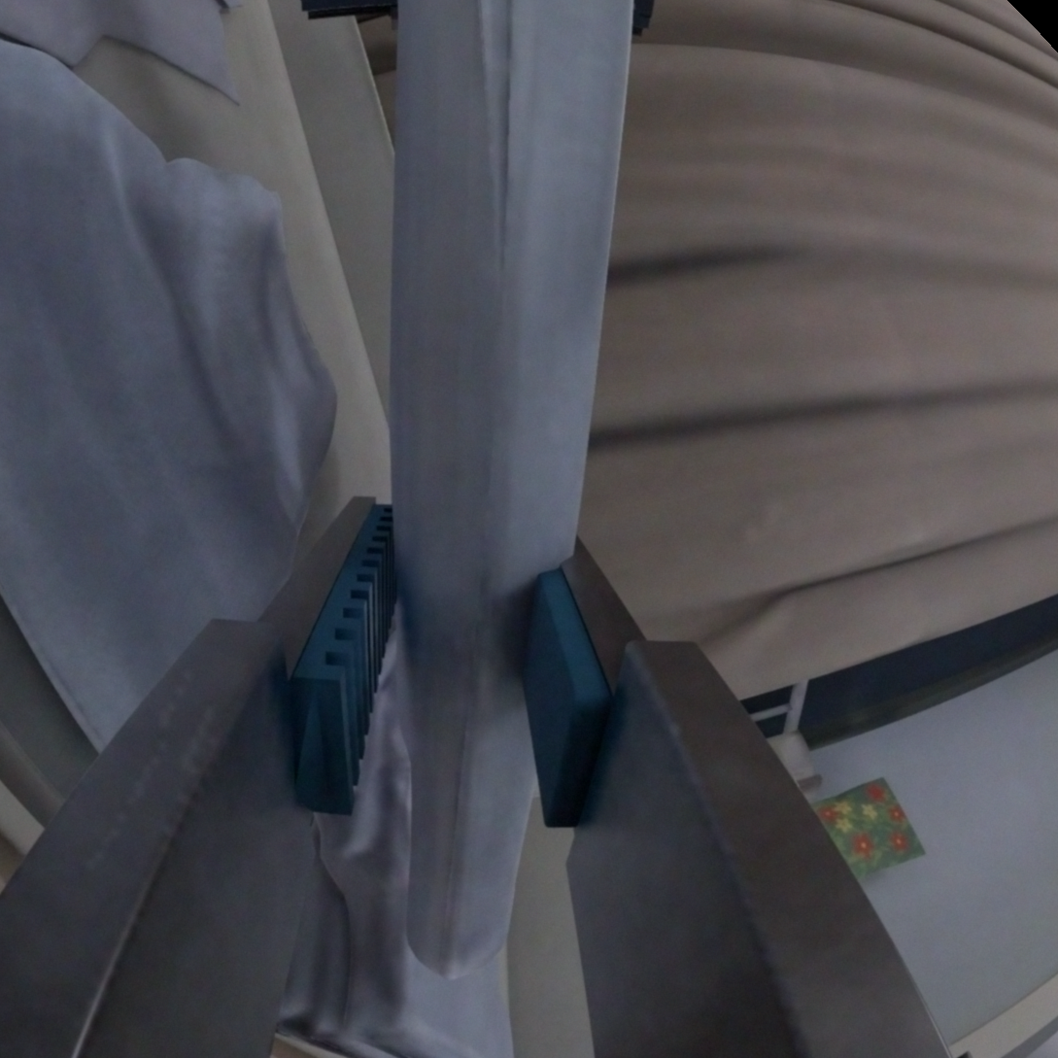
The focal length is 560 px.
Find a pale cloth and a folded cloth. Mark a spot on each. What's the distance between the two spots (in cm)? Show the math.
Pale cloth: pixel (88, 291), depth ≈ 12.2 cm
Folded cloth: pixel (463, 162), depth ≈ 4.1 cm
Gap across the image ≈ 11.6 cm
Depth gap = 12.2 - 4.1 = 8.1 cm
Straight-line distance = √(gap across the image² + depth gap²) = √(11.6² + 8.1²) = 14.1 cm
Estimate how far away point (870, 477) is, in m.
0.751
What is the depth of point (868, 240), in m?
0.518
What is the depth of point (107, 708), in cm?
12.7
